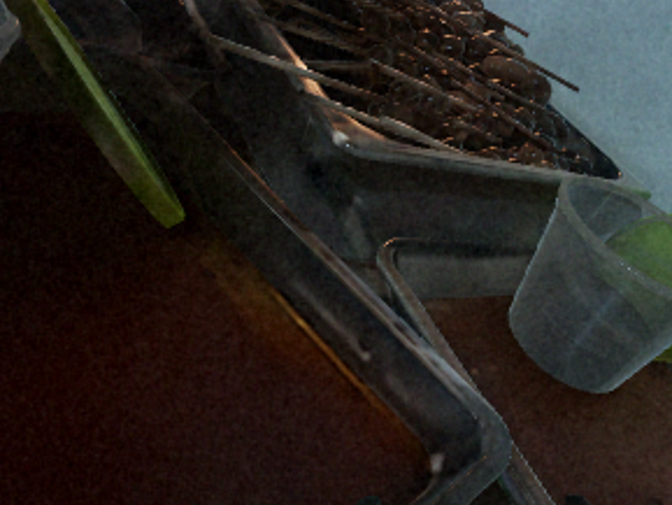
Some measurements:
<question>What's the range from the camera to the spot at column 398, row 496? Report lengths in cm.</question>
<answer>25.4 centimetres</answer>
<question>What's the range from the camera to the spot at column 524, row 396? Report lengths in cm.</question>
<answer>34.5 centimetres</answer>
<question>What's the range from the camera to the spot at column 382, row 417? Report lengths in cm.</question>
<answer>28.9 centimetres</answer>
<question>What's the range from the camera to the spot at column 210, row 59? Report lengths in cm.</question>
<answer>50.5 centimetres</answer>
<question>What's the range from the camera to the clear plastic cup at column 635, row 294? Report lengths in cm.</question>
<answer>30.7 centimetres</answer>
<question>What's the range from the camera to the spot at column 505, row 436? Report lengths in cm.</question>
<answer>25.8 centimetres</answer>
